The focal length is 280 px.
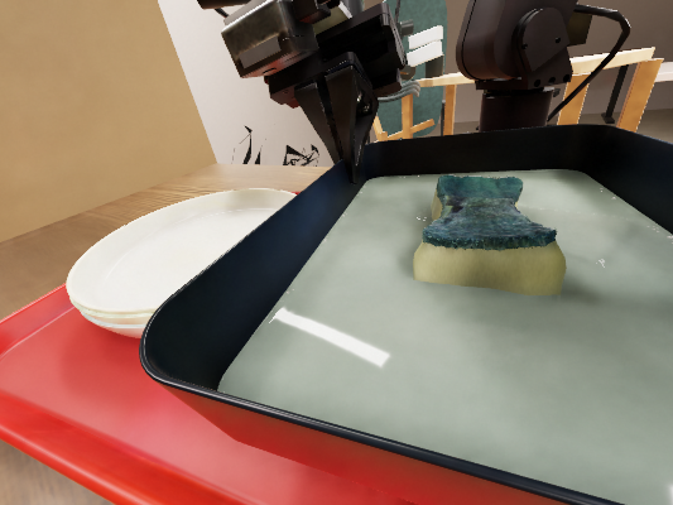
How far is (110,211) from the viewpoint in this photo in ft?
1.521

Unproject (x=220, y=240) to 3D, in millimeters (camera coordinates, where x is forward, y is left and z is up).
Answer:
(253, 107, 11)

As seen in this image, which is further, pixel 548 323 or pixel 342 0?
pixel 342 0

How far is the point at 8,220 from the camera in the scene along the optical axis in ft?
1.343

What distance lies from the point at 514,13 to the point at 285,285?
28.4 cm

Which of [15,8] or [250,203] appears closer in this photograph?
[250,203]

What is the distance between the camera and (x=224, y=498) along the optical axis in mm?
102

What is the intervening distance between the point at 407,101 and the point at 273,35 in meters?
1.215

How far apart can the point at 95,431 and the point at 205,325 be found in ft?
0.343

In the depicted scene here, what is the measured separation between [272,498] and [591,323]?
5.04 inches

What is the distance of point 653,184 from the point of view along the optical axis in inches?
5.98

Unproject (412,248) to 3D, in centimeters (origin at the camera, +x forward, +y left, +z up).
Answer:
(15.6, -4.1, 0.2)

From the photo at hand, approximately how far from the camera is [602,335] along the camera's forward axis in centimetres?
9.4

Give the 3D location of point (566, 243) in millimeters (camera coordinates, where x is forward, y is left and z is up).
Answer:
(139, -111, 5)

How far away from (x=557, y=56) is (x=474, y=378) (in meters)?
0.295

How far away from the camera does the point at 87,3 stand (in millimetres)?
462

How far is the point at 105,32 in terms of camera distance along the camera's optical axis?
0.487 m

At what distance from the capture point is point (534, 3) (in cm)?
22.8

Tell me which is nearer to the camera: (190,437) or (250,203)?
(190,437)

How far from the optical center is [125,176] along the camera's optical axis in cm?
53.6

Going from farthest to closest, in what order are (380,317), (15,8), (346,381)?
(15,8)
(380,317)
(346,381)

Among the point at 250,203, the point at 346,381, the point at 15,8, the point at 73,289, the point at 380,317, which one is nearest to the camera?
the point at 346,381

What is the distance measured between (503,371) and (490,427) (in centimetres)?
1.9
